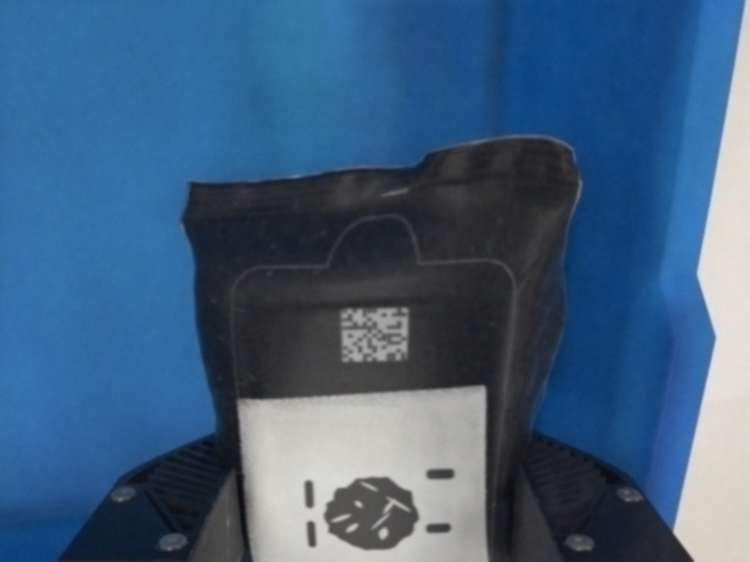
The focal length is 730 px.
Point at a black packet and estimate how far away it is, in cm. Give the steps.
Location: (345, 438)
Opposite edges: (208, 389), (560, 342)
Size in the image = √((560 − 208)² + (389 − 342)²) = 355 px
Actual size ≈ 8.0 cm
Distance from the camera = focal length × actual size / size in the image = 730 × 8.0 / 355 = 16.5 cm
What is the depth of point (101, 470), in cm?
24.0
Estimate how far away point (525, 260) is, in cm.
14.9
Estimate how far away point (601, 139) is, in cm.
17.9
